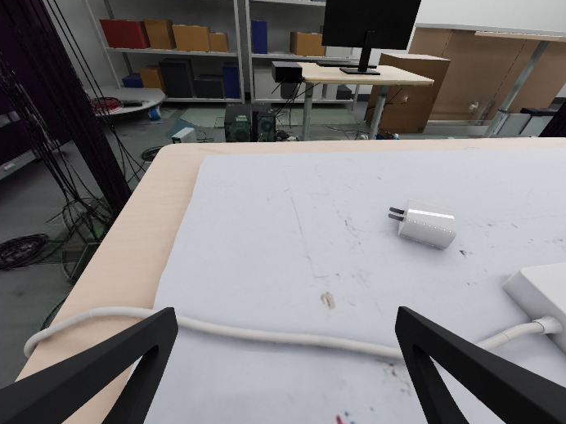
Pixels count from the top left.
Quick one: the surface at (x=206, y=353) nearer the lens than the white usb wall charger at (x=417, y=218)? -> yes
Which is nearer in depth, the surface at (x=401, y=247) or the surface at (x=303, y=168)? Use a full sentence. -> Between the surface at (x=401, y=247) and the surface at (x=303, y=168), the one more in the foreground is the surface at (x=401, y=247).
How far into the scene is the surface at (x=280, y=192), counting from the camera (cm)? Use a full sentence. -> The surface at (x=280, y=192) sits 32.0 cm from the camera.
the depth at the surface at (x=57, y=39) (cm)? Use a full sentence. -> The camera is separated from the surface at (x=57, y=39) by 74.3 cm.
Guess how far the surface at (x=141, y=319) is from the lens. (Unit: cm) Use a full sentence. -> From the lens, the surface at (x=141, y=319) is about 19.8 cm away.
